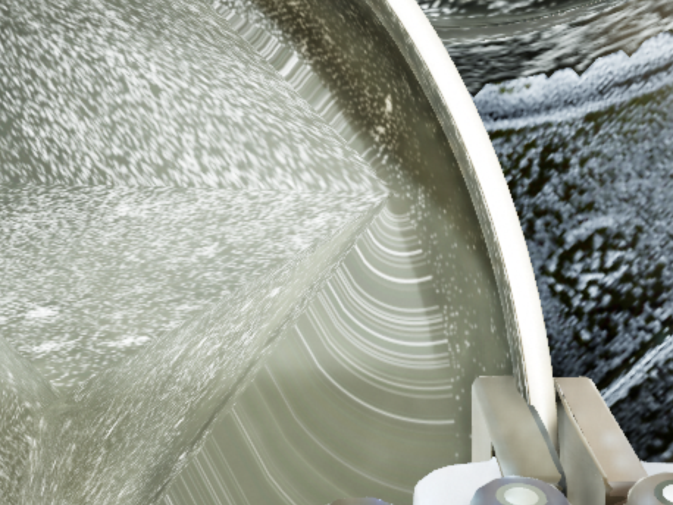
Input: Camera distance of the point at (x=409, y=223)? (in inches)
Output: 8.1 in.
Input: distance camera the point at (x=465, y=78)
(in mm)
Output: 218 mm.
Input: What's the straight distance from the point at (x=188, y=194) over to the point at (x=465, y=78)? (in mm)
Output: 67 mm.
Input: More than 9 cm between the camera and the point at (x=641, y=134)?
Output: Yes.
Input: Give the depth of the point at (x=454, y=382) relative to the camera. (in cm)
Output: 20.2 cm.
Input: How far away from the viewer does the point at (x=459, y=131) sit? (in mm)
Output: 157 mm.
